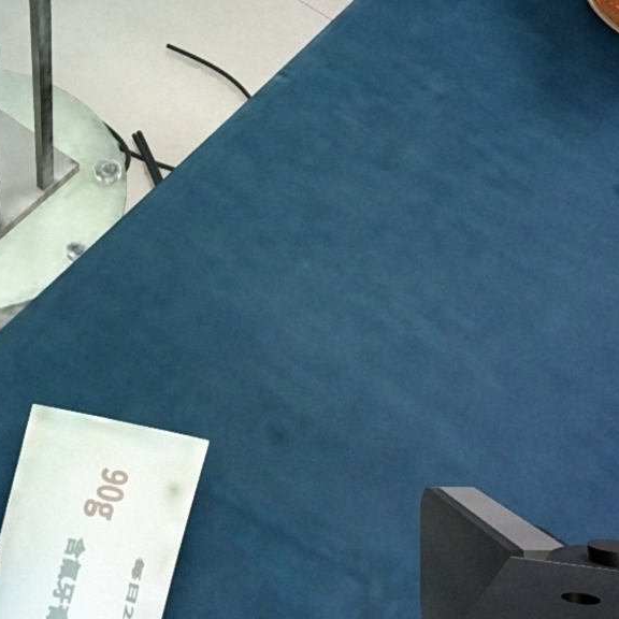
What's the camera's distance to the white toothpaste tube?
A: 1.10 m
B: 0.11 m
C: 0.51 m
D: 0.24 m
D
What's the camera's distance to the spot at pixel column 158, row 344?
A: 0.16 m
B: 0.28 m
B
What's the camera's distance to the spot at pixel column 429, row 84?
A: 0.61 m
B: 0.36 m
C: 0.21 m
B
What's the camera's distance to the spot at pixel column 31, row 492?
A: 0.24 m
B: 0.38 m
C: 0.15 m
A
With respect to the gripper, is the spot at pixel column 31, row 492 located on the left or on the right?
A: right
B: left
B
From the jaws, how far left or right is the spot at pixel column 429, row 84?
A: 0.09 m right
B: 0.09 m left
A
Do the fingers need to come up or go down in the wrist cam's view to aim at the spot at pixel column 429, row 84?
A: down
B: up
B
